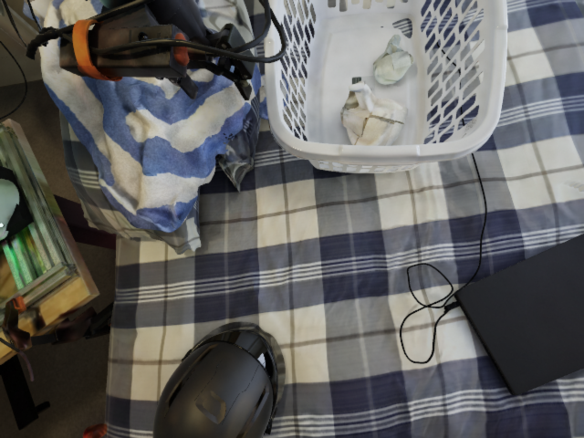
Any idea how wide the small pale green cloth located at (391,61) is? Answer in centimetres. Reply in plain English. -> For the small pale green cloth located at (391,61), the width is 7.8 cm.
Which is nearer in depth, the white laundry basket or the small cream towel located at (361,112)? Reply in plain English. -> Of the white laundry basket and the small cream towel located at (361,112), the one in front from the camera's view is the small cream towel.
Please estimate how far the white laundry basket located at (354,47) lies from the black helmet located at (229,378). Answer in centimetres. Reply in plain English. -> distance from the white laundry basket located at (354,47) to the black helmet located at (229,378) is roughly 87.3 cm
Work out whether the small pale green cloth located at (391,61) or the black helmet is the more distant one. Reply in plain English. -> Between the small pale green cloth located at (391,61) and the black helmet, the object deeper in the scene is the small pale green cloth.
